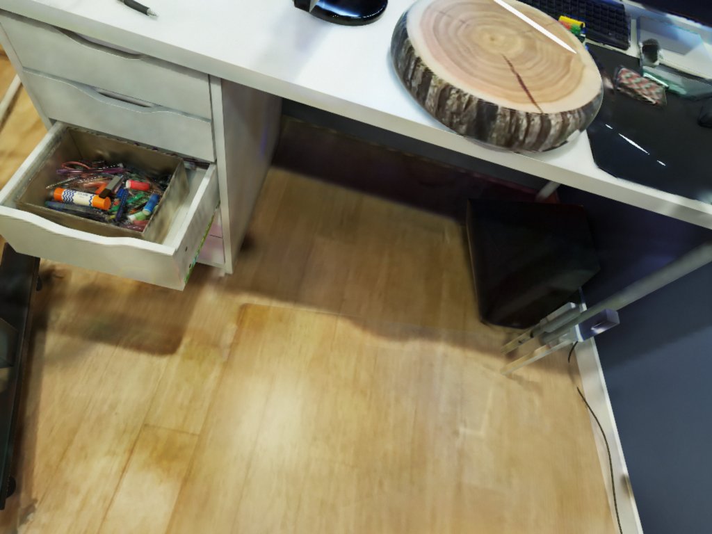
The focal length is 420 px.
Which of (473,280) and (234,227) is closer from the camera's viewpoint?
(234,227)

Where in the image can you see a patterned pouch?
(646, 92)

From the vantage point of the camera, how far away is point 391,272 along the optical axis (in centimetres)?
138.8

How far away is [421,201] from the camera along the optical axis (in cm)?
157.3

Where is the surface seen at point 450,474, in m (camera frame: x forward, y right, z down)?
(1.122, 0.255, 0.558)

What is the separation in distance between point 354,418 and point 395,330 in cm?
29.5

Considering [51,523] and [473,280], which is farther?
[473,280]

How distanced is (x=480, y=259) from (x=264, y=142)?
76.2 centimetres

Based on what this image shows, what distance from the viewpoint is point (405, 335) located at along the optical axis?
1289mm

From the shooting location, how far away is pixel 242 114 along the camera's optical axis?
0.886 meters

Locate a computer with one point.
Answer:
[521, 279]

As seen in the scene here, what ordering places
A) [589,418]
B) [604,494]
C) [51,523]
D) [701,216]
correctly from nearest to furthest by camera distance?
[701,216]
[51,523]
[604,494]
[589,418]

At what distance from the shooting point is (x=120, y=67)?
69.2cm

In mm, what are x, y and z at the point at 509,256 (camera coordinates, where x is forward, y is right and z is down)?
(1273, 467, -31)

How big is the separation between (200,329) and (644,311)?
1249 mm

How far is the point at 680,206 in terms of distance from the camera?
714 millimetres

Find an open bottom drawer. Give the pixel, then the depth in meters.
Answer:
[53, 243], 0.761 meters

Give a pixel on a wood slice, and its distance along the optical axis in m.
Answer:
(515, 54), 0.673 m

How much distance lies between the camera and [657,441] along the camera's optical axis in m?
1.085

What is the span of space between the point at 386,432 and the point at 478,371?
0.353m

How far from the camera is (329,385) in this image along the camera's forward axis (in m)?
1.162
